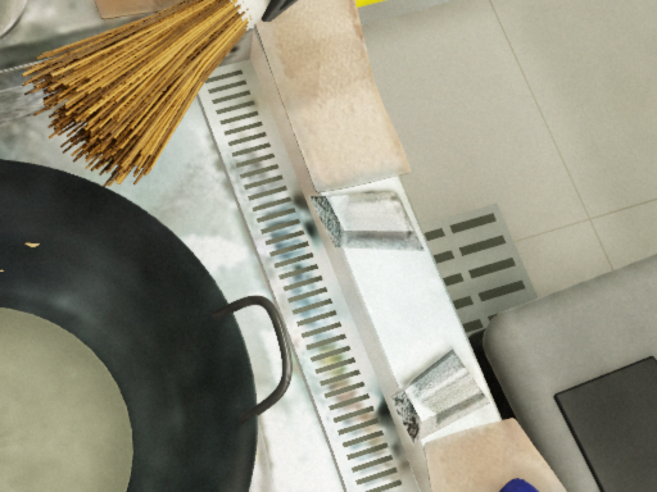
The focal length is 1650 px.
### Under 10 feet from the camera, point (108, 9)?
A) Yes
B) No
A)

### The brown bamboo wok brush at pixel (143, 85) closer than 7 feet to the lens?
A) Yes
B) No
A)

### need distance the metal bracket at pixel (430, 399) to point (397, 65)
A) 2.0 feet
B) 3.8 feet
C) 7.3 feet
B)

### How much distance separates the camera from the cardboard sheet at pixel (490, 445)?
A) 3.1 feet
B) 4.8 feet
B)

